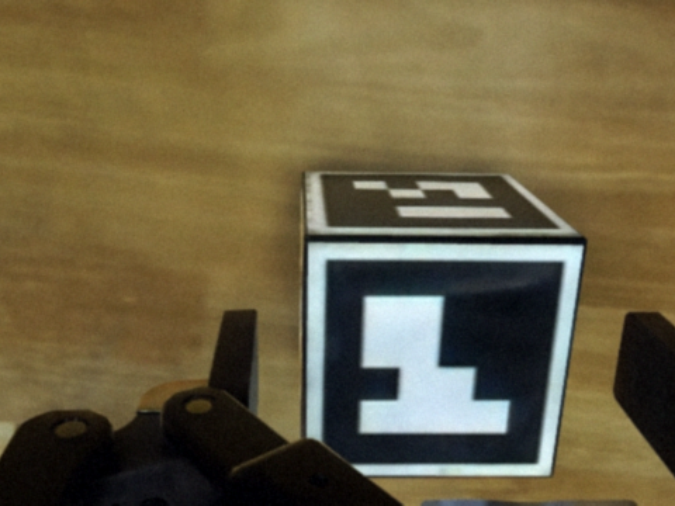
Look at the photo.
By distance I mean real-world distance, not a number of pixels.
Prompt: Tell me how far it is between point x=464, y=326 and point x=667, y=505. Tell me briefly.
Response: Just about 135 mm.

Prompt: Let me know the depth of point x=464, y=326. Tell me briefly.
Response: About 150 mm.

Prompt: camera to point x=512, y=388 distance pls
Tell me briefly.
Response: 156 mm from the camera.

Prompt: Tell me the distance between the camera and point x=170, y=492. Answer in a sentence.
Response: I'd estimate 110 mm.

Prompt: how far point x=360, y=229 from point x=170, y=492
Answer in a sentence.
Response: That's roughly 63 mm.

Prompt: Of point x=667, y=505 and point x=464, y=318, which sits deeper in the scene? Answer in a sentence.
Response: That would be point x=667, y=505.

